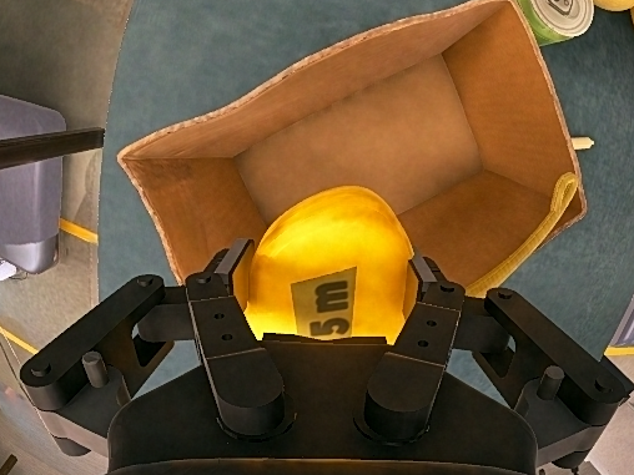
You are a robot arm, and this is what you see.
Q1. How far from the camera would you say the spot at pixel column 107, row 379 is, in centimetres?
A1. 7.2

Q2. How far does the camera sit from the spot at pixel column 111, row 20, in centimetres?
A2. 91.6

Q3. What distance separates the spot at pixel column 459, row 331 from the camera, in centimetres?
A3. 10.6

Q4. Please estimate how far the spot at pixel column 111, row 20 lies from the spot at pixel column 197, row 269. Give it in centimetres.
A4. 119.5

